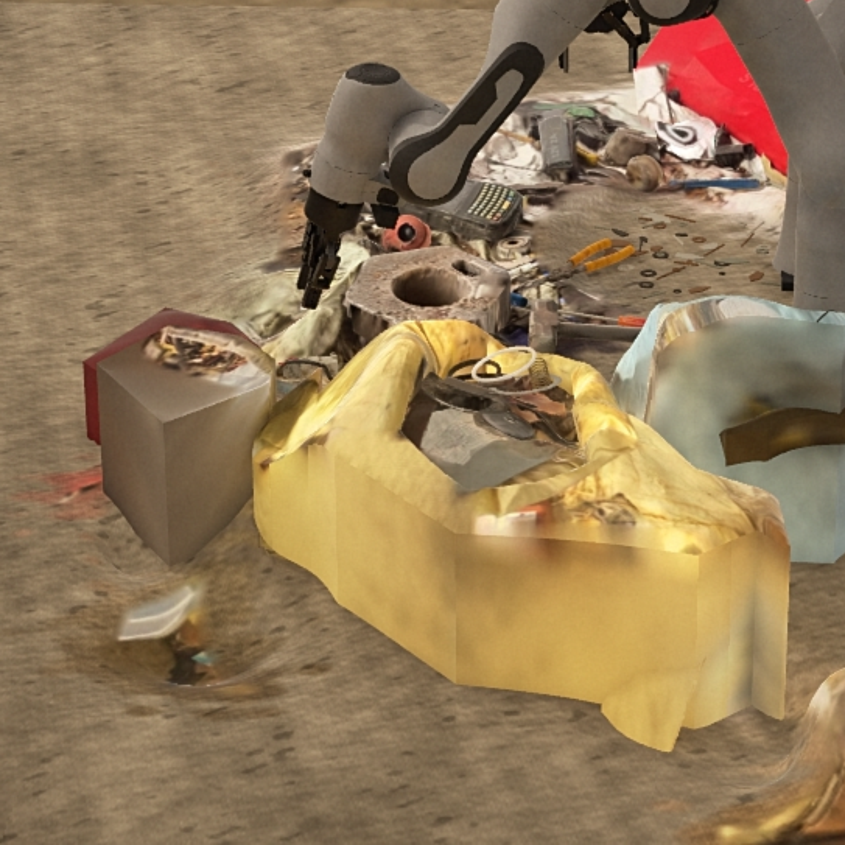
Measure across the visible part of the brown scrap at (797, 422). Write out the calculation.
True size ~ 4.9 cm
Endpoints: (794, 407), (803, 447)
Size in pixels = sqrt((803 - 794)**2 + (447 - 407)**2) = 41 px
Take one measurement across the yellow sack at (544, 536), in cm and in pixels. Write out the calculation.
True size ~ 38.1 cm
Endpoints: (448, 678), (629, 414)
Size in pixels = sqrt((629 - 448)**2 + (678 - 414)**2) = 320 px
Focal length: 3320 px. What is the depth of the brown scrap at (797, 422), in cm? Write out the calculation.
Distance from the camera = focal length * true size / size in pixels = 3320 * 4.9 / 41 = 396.8 cm
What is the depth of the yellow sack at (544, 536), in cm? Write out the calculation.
Distance from the camera = focal length * true size / size in pixels = 3320 * 38.1 / 320 = 395.3 cm
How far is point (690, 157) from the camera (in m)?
5.257
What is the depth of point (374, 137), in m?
4.340
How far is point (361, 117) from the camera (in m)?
4.322
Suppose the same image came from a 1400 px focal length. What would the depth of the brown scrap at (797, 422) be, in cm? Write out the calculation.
Distance from the camera = focal length * true size / size in pixels = 1400 * 4.9 / 41 = 167.3 cm
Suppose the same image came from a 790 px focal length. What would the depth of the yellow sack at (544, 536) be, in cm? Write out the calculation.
Distance from the camera = focal length * true size / size in pixels = 790 * 38.1 / 320 = 94.1 cm
